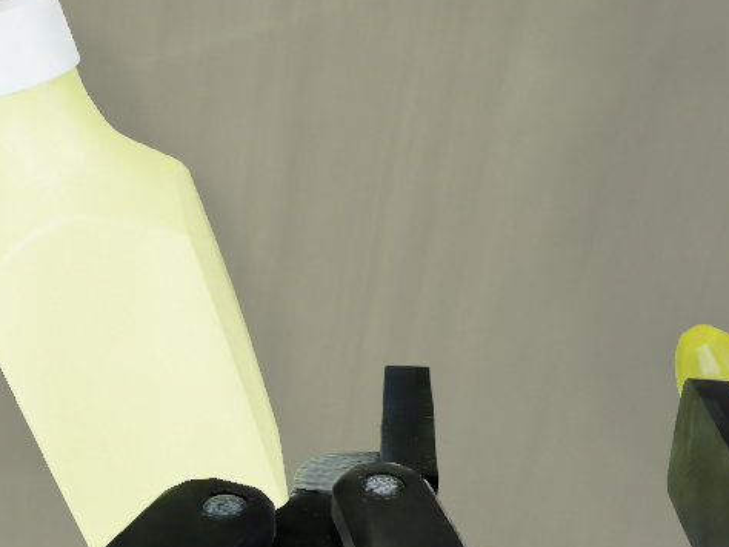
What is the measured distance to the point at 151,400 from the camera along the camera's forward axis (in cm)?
22.7

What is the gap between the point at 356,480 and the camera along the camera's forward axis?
12.1 centimetres

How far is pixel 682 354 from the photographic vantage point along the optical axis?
0.939ft

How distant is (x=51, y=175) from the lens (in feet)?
0.689

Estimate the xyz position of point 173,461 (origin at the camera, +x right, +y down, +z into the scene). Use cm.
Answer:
(-4.5, 4.4, 23.5)

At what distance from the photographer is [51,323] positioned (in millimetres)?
216

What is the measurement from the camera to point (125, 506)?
9.34 inches

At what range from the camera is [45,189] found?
0.209 m

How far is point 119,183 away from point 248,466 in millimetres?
73

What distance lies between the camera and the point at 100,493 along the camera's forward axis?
23.4 cm

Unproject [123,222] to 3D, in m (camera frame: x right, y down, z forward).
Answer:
(-0.049, -0.010, 0.210)
